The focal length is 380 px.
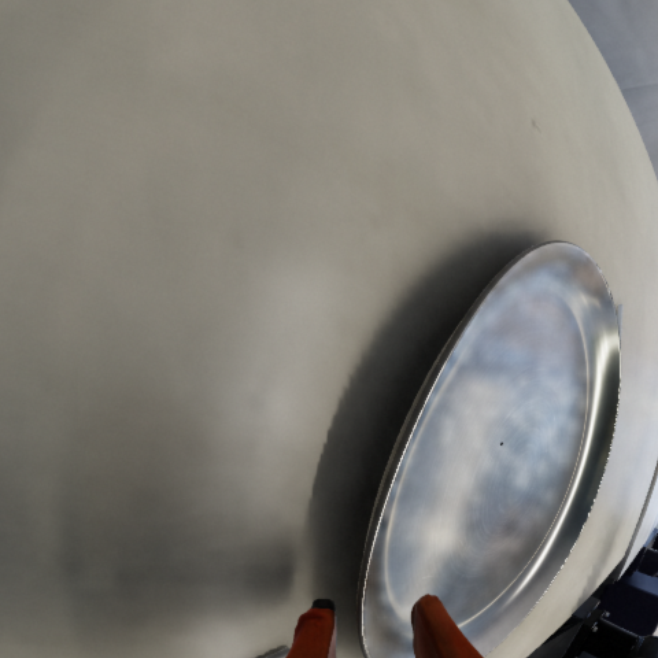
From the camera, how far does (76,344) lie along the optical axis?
0.08m

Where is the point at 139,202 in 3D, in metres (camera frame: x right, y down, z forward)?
(-0.046, -0.031, 0.081)

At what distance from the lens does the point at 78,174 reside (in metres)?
0.07

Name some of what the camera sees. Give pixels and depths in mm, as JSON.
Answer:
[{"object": "metal plate", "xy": [517, 459], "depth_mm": 182}]

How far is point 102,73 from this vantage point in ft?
0.23

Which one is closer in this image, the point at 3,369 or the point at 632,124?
the point at 3,369

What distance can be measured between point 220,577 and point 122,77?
0.472ft

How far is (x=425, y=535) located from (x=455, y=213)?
0.443 ft

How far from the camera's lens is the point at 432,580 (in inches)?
6.06

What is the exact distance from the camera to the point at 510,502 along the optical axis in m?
0.18

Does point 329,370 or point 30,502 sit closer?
point 30,502

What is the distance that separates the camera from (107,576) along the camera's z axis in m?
0.08

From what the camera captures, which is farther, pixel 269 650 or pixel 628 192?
pixel 628 192

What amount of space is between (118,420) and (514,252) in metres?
0.17

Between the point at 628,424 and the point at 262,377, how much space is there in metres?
0.46

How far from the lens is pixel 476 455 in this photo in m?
0.16

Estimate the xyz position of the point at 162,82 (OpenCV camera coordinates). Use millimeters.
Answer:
(-44, -64, 79)

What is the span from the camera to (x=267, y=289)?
0.10 meters
